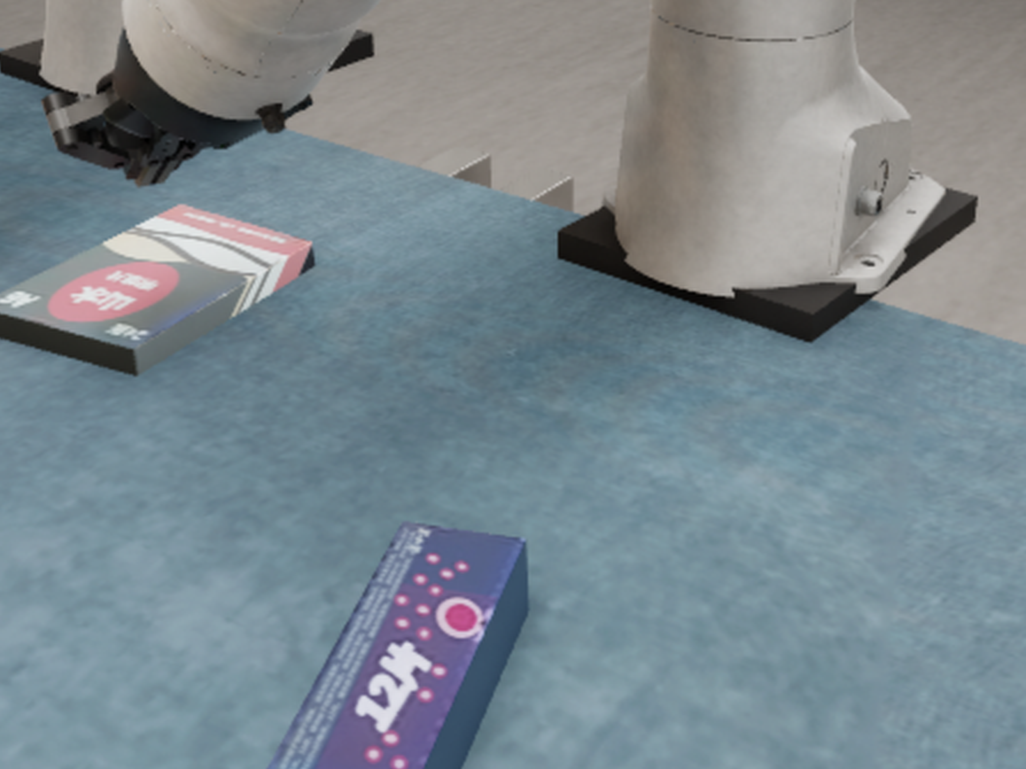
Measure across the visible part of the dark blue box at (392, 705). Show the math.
Actual size ≈ 6.3 cm
Edges: (319, 674), (474, 741)
Size in pixels = √((474 - 319)² + (741 - 674)²) = 169 px
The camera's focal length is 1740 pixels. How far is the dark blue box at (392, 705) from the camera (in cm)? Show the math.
Depth = focal length · actual size / size in pixels = 1740 · 6.3 / 169 = 64.9 cm
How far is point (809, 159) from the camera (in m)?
0.929
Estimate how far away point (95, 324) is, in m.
0.887
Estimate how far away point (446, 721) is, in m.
0.605
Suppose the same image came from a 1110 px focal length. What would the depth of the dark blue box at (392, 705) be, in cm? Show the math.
Depth = focal length · actual size / size in pixels = 1110 · 6.3 / 169 = 41.4 cm
